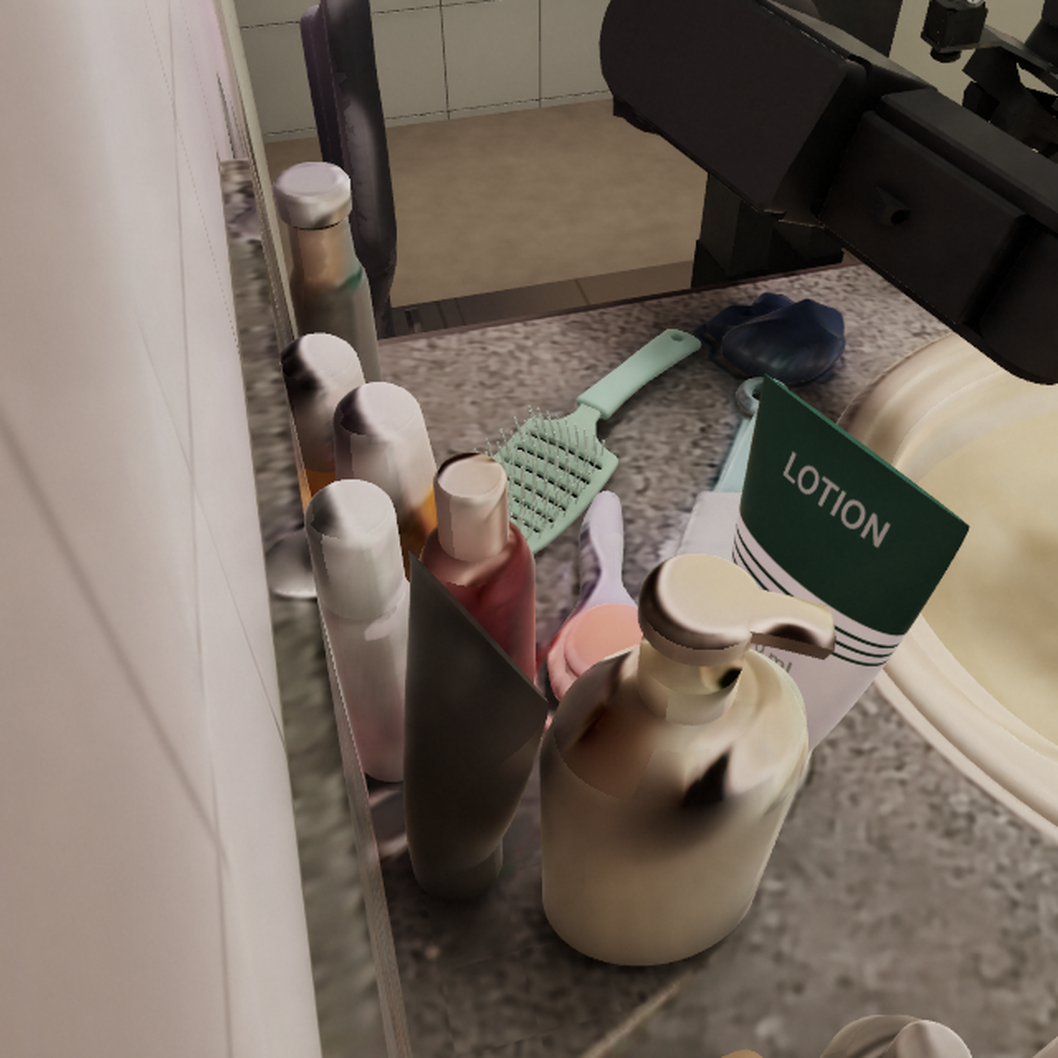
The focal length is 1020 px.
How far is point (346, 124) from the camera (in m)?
0.701
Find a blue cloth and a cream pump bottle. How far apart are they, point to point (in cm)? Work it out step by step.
Blue cloth: pixel (786, 329), depth ≈ 65.4 cm
Cream pump bottle: pixel (685, 858), depth ≈ 34.0 cm
Offset across the image ≈ 26.3 cm
Depth offset = 65.4 − 34.0 = 31.4 cm
Straight-line distance = √(offset across the image² + depth offset²) = √(26.3² + 31.4²) = 41.0 cm
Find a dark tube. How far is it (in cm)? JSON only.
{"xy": [458, 700], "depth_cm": 34.8}
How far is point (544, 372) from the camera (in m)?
0.682
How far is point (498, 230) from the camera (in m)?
2.307
